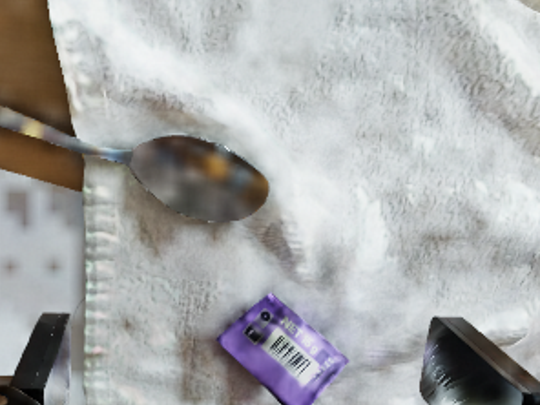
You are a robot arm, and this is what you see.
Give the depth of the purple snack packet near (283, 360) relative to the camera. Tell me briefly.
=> Close to 35.7 cm.
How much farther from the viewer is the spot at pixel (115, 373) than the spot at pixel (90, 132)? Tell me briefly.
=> It's 5.4 cm farther away.
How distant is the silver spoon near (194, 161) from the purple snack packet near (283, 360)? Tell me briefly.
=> It comes to 12.1 cm.
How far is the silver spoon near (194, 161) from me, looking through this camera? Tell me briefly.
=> Around 32.0 cm.
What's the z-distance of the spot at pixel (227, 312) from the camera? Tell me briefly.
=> Close to 35.6 cm.
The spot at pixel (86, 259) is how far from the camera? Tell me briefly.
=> Roughly 32.2 cm from the viewpoint.
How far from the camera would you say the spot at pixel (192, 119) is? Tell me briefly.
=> The camera is 30.3 cm from the spot at pixel (192, 119).
